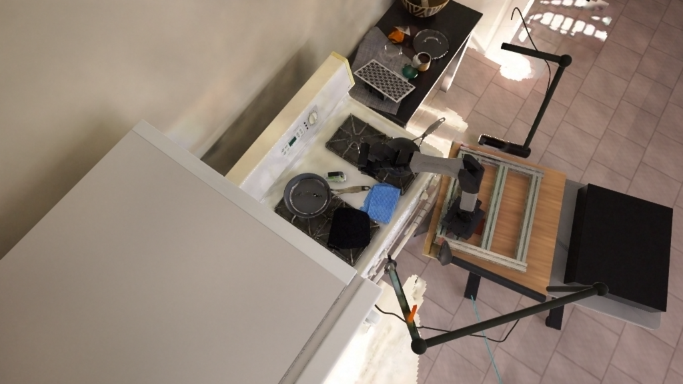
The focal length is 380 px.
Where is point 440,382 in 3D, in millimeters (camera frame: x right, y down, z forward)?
(595, 1144, 2274)

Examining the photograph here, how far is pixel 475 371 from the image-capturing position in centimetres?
229.2

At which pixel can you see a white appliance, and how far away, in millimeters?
[347, 325], 793 millimeters

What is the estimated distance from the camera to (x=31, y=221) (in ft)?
3.350

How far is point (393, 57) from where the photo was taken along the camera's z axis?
7.139 ft

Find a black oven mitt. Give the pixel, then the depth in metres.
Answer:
(353, 221), 1.605 metres

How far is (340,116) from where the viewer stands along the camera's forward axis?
186.9 centimetres

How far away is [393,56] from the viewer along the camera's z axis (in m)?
2.179

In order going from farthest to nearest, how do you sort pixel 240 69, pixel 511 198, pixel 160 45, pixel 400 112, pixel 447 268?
pixel 447 268 > pixel 400 112 > pixel 511 198 > pixel 240 69 > pixel 160 45

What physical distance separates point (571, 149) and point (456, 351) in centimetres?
168.9

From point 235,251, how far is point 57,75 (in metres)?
0.573

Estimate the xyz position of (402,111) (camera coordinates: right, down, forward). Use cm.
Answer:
(33.2, -44.1, 205.8)

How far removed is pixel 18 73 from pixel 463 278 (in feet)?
7.819

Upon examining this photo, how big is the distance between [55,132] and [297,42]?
3.326 feet

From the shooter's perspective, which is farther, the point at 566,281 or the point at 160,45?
the point at 566,281

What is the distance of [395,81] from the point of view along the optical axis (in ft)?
6.875

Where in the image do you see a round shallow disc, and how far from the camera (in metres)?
[426, 44], 2.171 metres

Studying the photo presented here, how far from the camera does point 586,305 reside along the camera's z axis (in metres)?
1.678

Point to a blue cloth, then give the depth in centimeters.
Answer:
[379, 197], 171.7 centimeters

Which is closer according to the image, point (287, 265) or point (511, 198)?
point (287, 265)

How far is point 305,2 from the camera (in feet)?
5.022

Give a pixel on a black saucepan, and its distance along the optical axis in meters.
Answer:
(405,143), 1.719 meters
